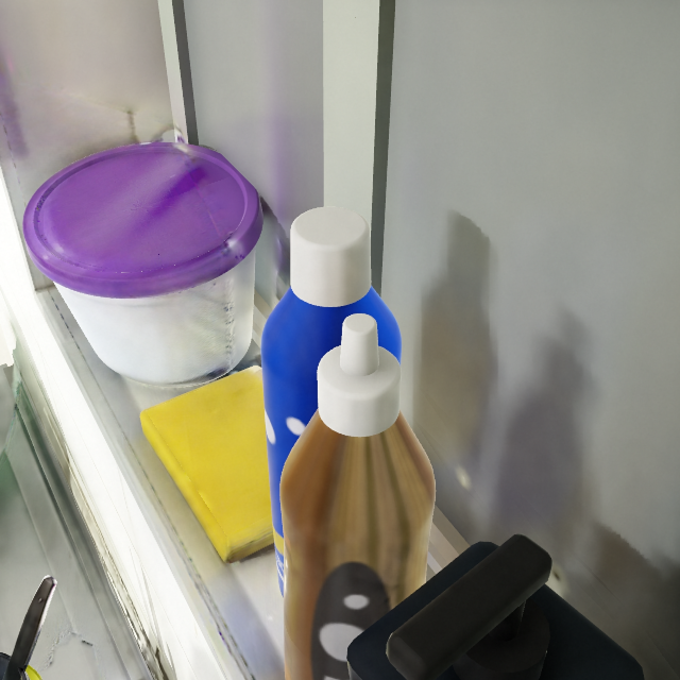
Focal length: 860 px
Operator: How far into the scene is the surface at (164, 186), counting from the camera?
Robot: Depth: 542 mm.
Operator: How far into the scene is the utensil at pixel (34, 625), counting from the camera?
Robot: Depth: 568 mm.
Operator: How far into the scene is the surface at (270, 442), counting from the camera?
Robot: Depth: 356 mm.
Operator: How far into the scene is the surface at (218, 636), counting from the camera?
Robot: Depth: 417 mm.
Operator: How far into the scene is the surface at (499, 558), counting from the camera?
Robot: Depth: 230 mm.
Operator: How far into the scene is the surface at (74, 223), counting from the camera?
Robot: Depth: 518 mm.
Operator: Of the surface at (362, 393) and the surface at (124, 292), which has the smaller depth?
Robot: The surface at (362, 393) is nearer the lens.
